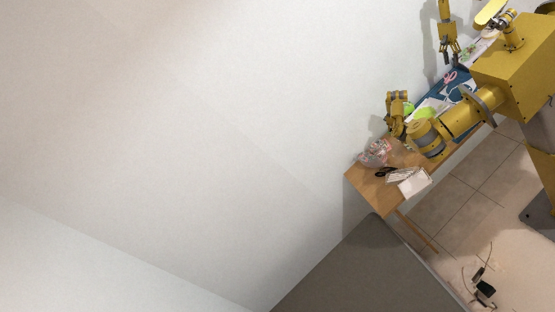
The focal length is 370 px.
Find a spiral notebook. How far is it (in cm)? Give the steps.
Location: (421, 178)
Edges: (402, 192), (428, 174)
Span in pixels = sqrt((428 - 402)^2 + (192 - 174)^2) = 32 px
True span: about 16.5 cm
Distance from the camera = focal length * true span / span in pixels = 370 * 16.5 / 32 = 190.8 cm
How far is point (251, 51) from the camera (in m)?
1.791
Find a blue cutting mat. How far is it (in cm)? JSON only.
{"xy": [461, 79], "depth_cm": 222.2}
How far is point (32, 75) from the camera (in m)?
1.485
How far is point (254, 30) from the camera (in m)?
1.756
